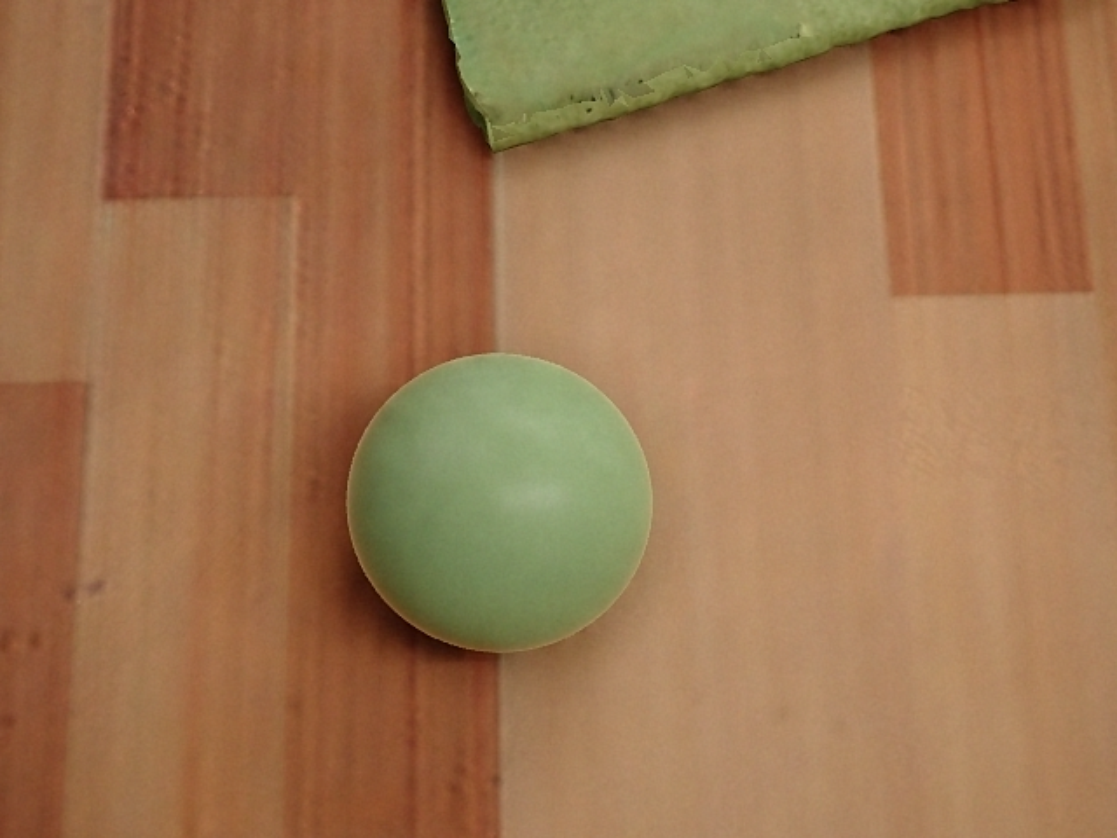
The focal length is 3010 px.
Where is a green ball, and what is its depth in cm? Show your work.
Location: (451, 465)
Endpoints: (347, 502), (652, 502)
Size in pixels = 652 − 347 = 305 px
Physical size ≈ 4.1 cm
Depth = focal length × physical size ÷ size in pixels = 3010 × 4.1 ÷ 305 = 40.5 cm
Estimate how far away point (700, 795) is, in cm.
41.5
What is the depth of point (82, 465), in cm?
43.8
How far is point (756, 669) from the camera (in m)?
0.423
